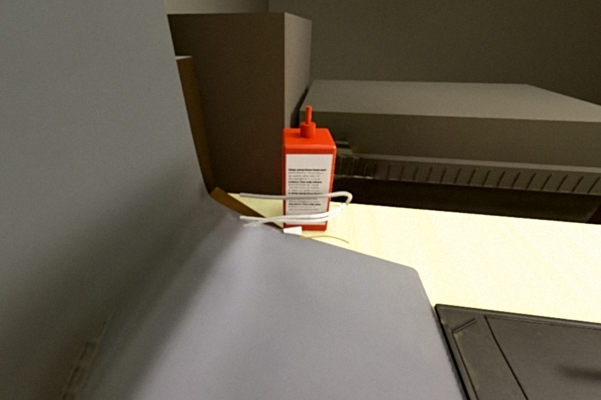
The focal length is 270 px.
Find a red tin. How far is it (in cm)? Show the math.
Position in the image: (303, 166)
Endpoints: (282, 151), (336, 151)
Span in pixels = 336 - 282 = 54 px
Actual span ≈ 6.2 cm
Distance = focal length * actual span / span in pixels = 270 * 6.2 / 54 = 31.0 cm
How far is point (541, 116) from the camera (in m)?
0.415
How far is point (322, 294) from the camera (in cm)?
28.4
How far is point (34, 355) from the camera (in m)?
0.158
